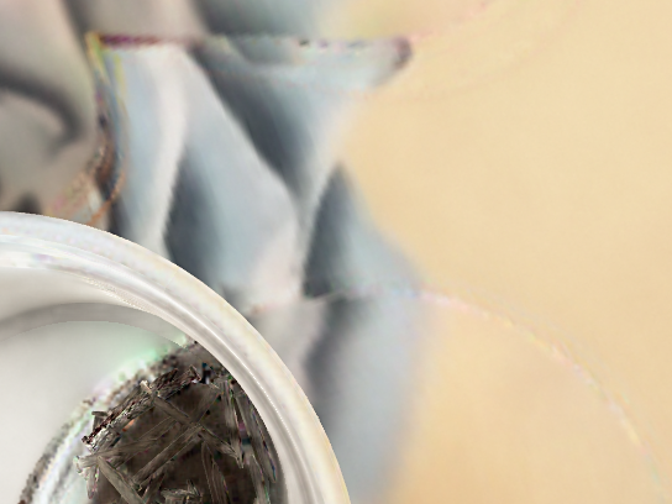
- the surface at (68, 234)-to-surface at (25, 483) depth gap: 70 mm.
- deeper of the surface at (122, 290) and the surface at (135, 353): The surface at (135, 353).
- true distance the surface at (29, 274) to the surface at (135, 353): 51 mm.
- camera range to the surface at (14, 439): 217 mm.
- the surface at (29, 274) observed depth: 170 mm.
- the surface at (68, 234)–the surface at (14, 439) distance: 90 mm.
- depth at the surface at (57, 384): 217 mm.
